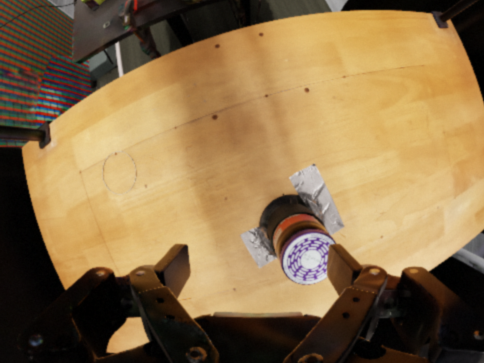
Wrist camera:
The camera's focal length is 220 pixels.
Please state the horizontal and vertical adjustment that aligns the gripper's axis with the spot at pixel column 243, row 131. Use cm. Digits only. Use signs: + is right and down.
(-2.1, -10.4)
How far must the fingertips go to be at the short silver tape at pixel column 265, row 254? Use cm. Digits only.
24.2
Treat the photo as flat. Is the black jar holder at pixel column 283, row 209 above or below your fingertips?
above
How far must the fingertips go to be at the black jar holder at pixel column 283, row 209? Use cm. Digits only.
19.3
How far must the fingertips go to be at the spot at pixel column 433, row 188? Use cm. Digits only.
43.2
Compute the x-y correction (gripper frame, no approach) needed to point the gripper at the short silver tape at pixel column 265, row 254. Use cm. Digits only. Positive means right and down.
(1.5, 10.1)
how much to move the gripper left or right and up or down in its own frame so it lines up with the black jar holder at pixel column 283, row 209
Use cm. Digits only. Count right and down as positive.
(4.0, 1.5)
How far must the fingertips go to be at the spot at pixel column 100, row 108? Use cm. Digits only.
40.8
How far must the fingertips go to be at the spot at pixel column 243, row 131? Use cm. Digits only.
24.6
